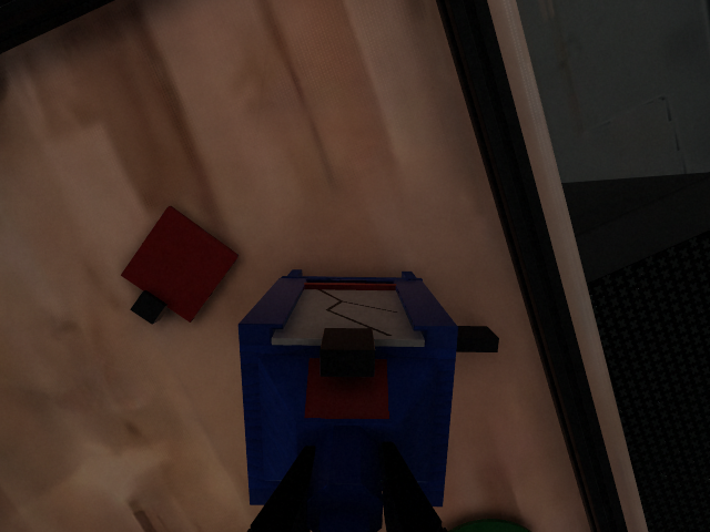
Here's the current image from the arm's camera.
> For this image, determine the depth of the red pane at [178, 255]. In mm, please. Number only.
228
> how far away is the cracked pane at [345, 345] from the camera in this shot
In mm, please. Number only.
109
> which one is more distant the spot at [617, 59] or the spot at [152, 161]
spot at [617, 59]
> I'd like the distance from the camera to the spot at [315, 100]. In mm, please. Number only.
212
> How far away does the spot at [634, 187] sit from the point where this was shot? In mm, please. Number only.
465
